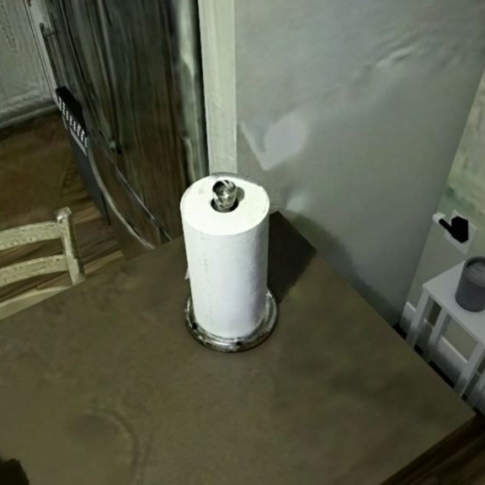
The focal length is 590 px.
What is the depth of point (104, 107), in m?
1.613
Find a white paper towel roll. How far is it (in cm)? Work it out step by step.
Position in the image: (237, 246)
Opposite edges: (187, 254), (267, 254)
Size in the image = 267 - 187 = 80 px
Real size ≈ 13.4 cm
Depth = focal length * real size / size in the image = 590 * 13.4 / 80 = 98.8 cm
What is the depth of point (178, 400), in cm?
104.1
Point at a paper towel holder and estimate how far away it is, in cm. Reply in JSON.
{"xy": [216, 342], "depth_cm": 109.4}
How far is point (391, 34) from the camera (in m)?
1.163
